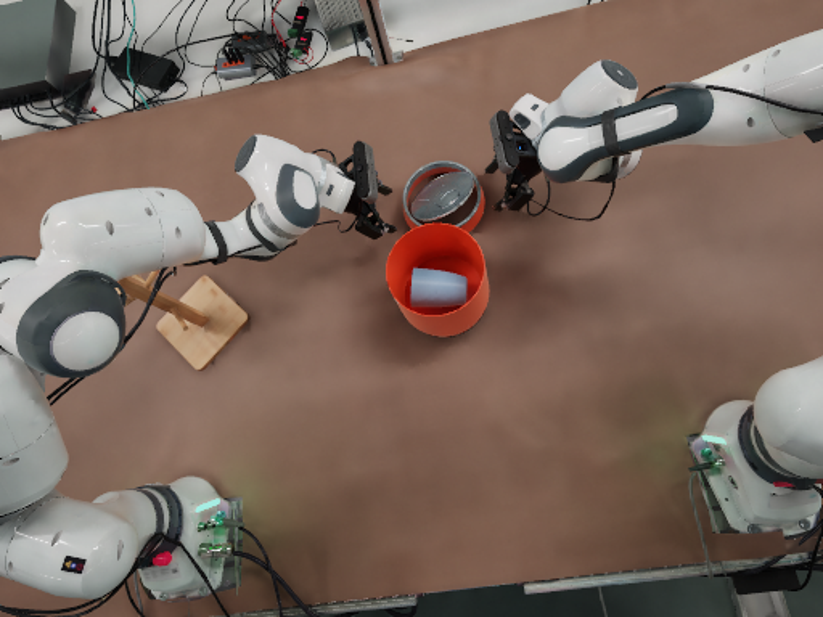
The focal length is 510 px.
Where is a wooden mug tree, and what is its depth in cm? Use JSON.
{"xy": [193, 320], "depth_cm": 108.2}
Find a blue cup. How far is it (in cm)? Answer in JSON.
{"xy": [425, 283], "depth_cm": 97.7}
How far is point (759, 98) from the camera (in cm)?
57.6
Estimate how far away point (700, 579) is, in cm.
149.1
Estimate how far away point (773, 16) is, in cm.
112.9
